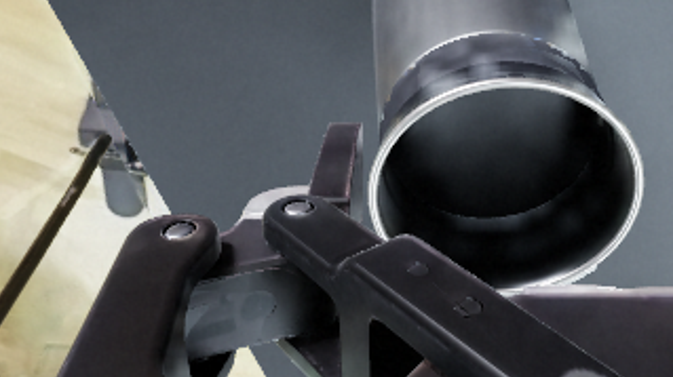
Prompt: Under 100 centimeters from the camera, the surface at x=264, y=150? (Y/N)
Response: Y

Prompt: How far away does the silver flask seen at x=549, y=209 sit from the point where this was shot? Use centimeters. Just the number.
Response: 24.2

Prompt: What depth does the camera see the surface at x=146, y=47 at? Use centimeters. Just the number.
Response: 43.9

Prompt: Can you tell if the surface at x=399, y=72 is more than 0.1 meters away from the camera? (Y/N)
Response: Y

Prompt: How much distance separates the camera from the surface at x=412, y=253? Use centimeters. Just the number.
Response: 9.1

